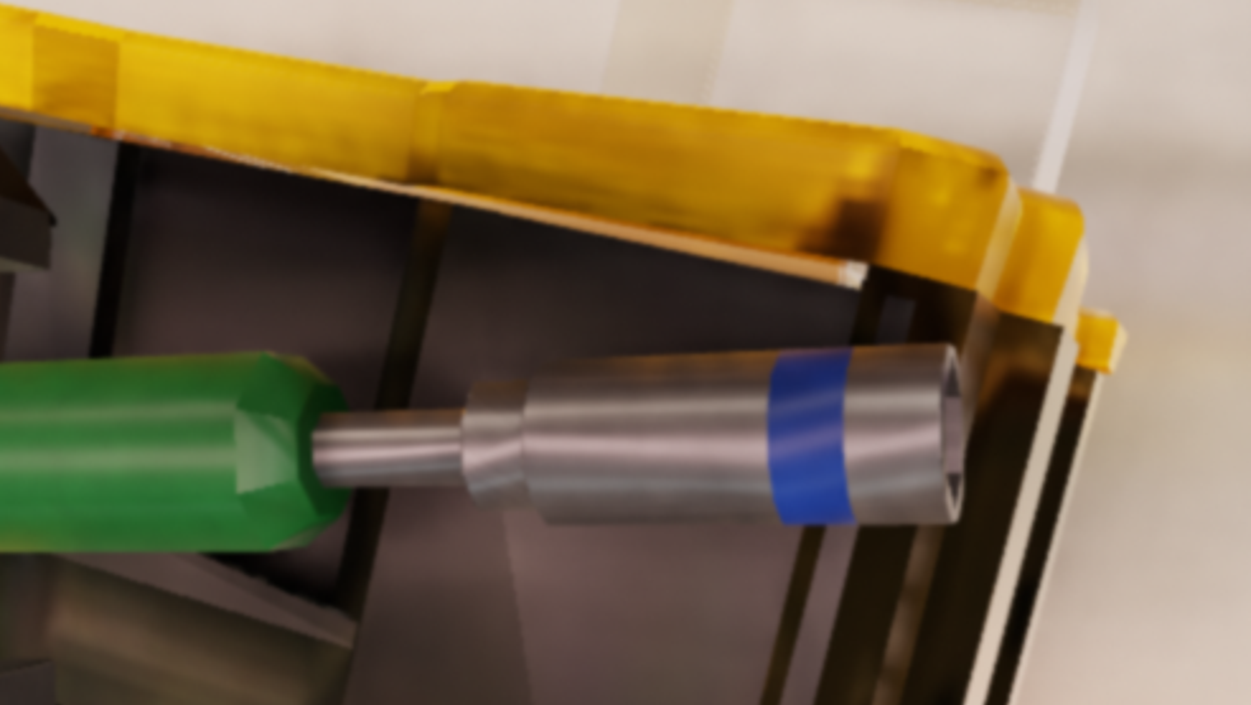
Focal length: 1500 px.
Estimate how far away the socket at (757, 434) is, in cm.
16.6
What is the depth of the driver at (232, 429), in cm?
18.2
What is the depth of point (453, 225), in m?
0.191
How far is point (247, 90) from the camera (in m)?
0.210
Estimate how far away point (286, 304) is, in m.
0.216
